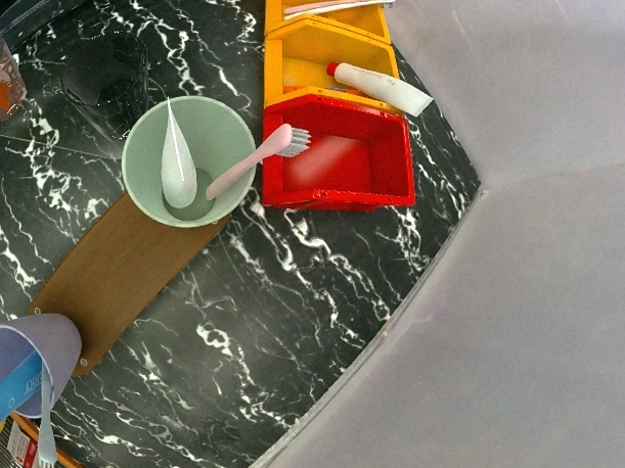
Straight-line distance, the blue toothpaste tube @ (28, 369) to the pink toothbrush @ (284, 135): 24.5 cm.
The distance separating the white toothpaste tube @ (373, 81) and the spot at (176, 270) is roughly 32.9 cm.
In the real scene, the spot at (317, 209) and the dark clear cup @ (114, 63) are separated by 30.0 cm, point to point.
The distance from the camera to the white toothpaste tube @ (373, 81) is 32.7 cm.
